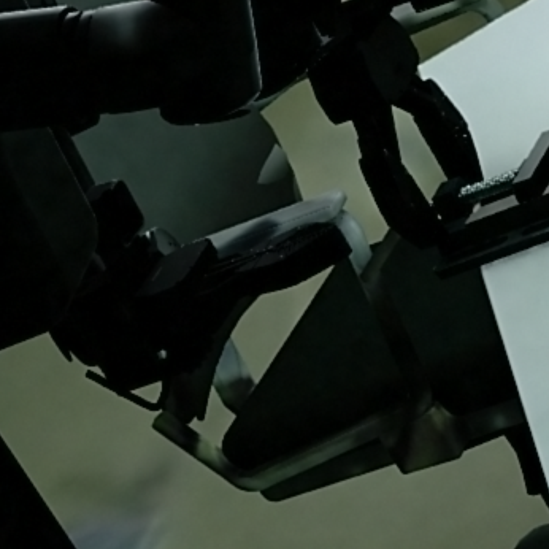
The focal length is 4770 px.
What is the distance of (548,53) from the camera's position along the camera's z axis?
4.102 m

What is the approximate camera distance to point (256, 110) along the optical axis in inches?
188.10

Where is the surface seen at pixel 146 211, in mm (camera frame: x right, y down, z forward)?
(-122, -60, 4560)

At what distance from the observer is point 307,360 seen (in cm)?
457.4

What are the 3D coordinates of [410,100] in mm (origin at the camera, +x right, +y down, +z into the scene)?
(108, -139, 3808)

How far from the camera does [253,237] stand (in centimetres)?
430.8

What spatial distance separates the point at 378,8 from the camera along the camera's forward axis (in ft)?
12.207

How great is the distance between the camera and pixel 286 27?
348.5 cm

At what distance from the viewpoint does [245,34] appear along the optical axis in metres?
3.402

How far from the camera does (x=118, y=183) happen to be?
3.957 m

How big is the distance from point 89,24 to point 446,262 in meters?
0.505

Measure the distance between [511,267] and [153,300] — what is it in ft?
1.153

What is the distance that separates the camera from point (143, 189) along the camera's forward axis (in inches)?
180.47

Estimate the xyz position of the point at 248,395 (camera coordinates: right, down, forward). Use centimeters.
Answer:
(-2.6, 12.0, 471.2)

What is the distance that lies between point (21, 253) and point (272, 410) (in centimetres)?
85.0
